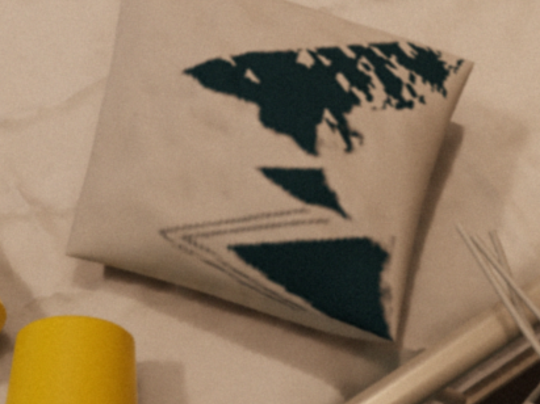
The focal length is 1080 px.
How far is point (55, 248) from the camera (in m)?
1.090
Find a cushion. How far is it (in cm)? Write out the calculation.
Pixel: (234, 112)
Endpoints: (101, 104), (424, 199)
Span in pixels = √((424 - 101)² + (199 - 104)²) = 337 px
Actual span ≈ 32.6 cm
Distance = focal length × actual span / span in pixels = 1080 × 32.6 / 337 = 104.5 cm
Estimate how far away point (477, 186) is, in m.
1.134
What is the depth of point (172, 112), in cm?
98.3
